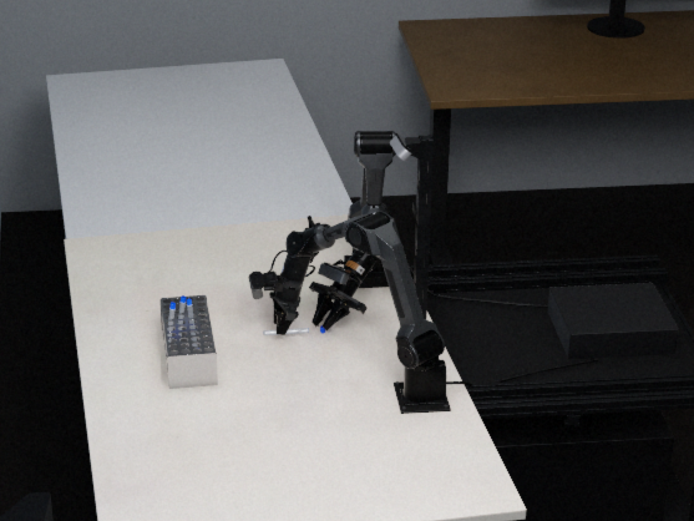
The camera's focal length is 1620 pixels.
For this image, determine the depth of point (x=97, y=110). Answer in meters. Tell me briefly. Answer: 5.10 meters.
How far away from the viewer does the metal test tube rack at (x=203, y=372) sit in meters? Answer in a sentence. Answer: I'd say 3.66 meters.
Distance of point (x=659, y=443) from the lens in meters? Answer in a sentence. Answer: That's 3.91 meters.
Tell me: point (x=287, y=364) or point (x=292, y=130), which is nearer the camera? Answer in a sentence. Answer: Point (x=287, y=364) is in front.
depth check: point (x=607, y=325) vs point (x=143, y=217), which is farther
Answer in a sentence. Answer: Point (x=143, y=217) sits farther back.
